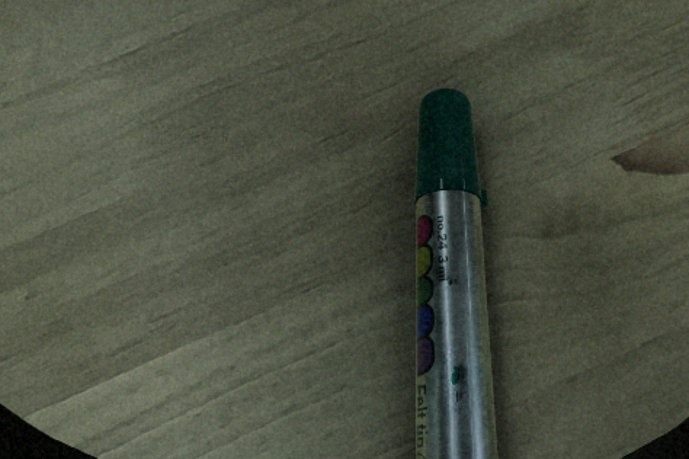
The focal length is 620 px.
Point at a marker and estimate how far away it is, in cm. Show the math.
Position in the image: (464, 427)
Edges: (415, 372), (490, 372)
Apparent size = 490 − 415 = 75 px
Actual size ≈ 1.8 cm
Distance = focal length × actual size / apparent size = 620 × 1.8 / 75 = 14.9 cm
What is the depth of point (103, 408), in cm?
16.7
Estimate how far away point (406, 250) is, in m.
0.17
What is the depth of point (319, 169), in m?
0.18
